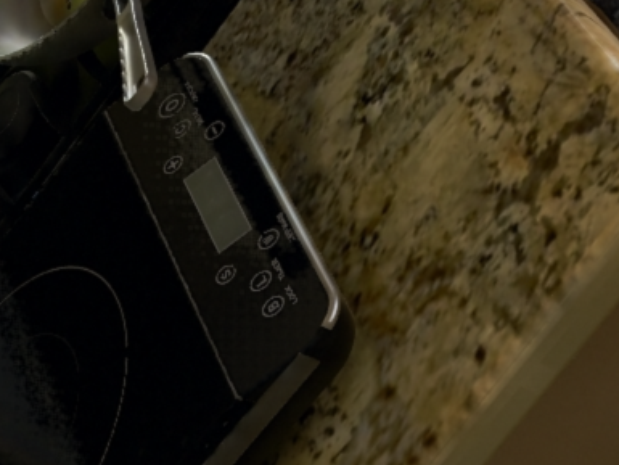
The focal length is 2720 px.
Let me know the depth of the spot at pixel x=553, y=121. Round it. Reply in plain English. I'd estimate 1.4m.
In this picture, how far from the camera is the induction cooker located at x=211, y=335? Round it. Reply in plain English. Approximately 1.5m.
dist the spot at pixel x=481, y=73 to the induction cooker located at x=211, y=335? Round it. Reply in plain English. They're about 0.2m apart.
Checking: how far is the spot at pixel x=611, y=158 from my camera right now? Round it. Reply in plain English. It's about 1.4m away.
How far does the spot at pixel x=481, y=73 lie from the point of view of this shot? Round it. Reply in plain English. The spot at pixel x=481, y=73 sits about 1.5m away.
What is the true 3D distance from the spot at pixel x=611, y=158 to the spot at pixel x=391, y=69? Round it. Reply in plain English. Estimated: 0.2m.
